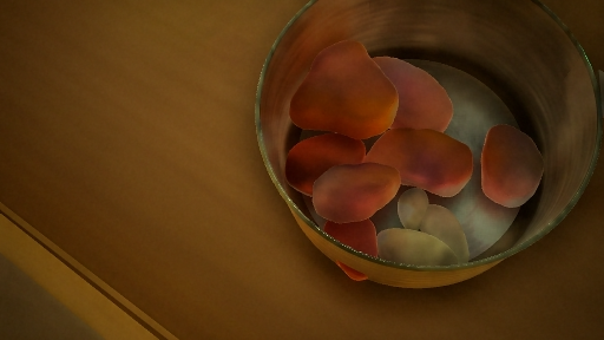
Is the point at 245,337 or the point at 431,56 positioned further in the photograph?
the point at 431,56

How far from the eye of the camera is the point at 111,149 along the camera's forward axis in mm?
166

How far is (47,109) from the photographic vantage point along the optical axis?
172 millimetres

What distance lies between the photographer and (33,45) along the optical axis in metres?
0.180

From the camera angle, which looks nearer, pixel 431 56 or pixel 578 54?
pixel 578 54

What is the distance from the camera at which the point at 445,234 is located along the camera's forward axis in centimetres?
14.4

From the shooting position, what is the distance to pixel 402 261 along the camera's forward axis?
14.2 centimetres

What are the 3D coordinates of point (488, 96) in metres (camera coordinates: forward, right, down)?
(0.162, 0.050, -0.020)

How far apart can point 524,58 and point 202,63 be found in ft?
0.284

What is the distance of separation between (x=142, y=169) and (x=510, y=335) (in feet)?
0.334

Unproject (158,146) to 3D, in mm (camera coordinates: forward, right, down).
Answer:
(165, -39, -6)

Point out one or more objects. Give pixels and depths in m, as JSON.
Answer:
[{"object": "sweet", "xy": [520, 157], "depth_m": 0.145}]

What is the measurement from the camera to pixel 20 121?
0.562ft

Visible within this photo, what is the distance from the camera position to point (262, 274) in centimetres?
15.1

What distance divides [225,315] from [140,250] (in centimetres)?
2.8

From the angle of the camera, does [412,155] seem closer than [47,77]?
Yes

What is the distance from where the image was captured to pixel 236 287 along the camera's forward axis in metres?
0.150

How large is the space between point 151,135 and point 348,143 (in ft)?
0.183
